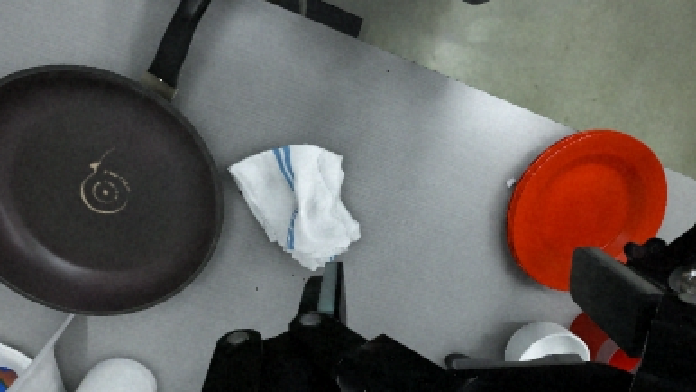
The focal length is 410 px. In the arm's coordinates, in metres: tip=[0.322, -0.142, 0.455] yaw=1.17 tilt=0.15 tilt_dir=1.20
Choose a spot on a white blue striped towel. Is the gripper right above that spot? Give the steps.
White blue striped towel: pixel (314, 223)
Where the gripper would land: (331, 135)
Offset right in the image ≈ -0.038 m
Offset up in the image ≈ -0.099 m
Image right, in the arm's axes = (cos(yaw), sin(yaw)) = (cos(1.17), sin(1.17)) = (0.390, 0.921)
Image up, in the arm's axes = (-sin(yaw), cos(yaw)) = (-0.921, 0.390)
Move = offset right * image right + offset up * image up = -0.038 * (0.390, 0.921) + (-0.099) * (-0.921, 0.390) = (0.076, -0.074) m
Goal = tip + move = (0.322, -0.142) + (0.076, -0.074) = (0.398, -0.216) m
Length of the move = sqrt(0.076^2 + (-0.074)^2) = 0.106 m
Lined up (within 0.02 m)? 0.106 >= 0.02, so no
